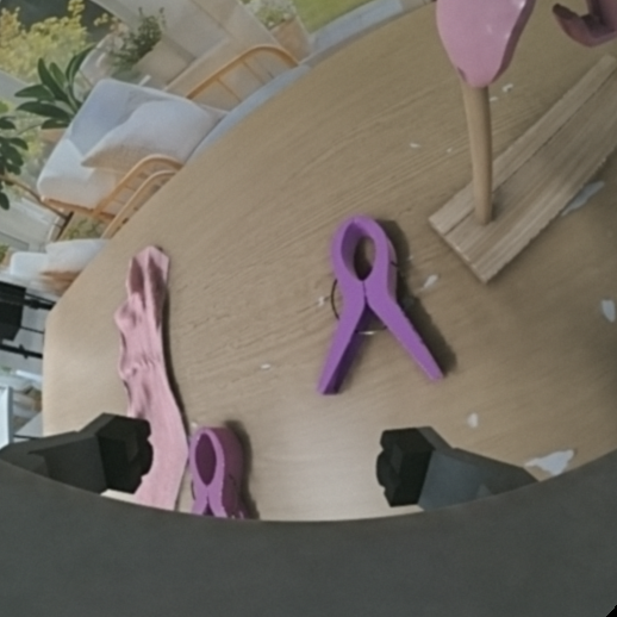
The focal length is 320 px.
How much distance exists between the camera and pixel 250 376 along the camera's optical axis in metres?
0.311

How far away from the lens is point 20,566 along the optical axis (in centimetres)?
1.6

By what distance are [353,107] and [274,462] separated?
0.396 metres

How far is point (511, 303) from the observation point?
0.214 m

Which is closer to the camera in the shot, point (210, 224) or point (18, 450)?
point (18, 450)

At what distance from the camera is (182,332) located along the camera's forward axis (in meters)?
0.375

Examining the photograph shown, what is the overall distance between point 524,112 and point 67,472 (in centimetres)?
40.1

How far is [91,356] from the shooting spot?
0.491 m

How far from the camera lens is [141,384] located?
0.380m

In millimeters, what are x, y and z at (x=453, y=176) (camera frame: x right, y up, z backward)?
(135, 117, -257)

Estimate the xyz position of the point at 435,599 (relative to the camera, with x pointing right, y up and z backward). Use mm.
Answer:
(15, -30, -22)

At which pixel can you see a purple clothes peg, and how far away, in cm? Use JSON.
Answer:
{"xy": [354, 311], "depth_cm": 24.5}

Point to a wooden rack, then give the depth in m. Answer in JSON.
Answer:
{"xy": [552, 154], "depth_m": 0.200}

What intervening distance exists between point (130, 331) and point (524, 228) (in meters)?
0.498

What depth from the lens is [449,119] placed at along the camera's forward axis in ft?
0.883

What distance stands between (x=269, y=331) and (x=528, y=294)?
0.234m

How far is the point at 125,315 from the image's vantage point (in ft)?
1.423

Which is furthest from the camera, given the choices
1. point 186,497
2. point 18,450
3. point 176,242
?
point 176,242

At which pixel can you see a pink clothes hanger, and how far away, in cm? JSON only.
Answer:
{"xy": [493, 18], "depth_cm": 3.7}

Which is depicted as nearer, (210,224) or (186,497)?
(186,497)
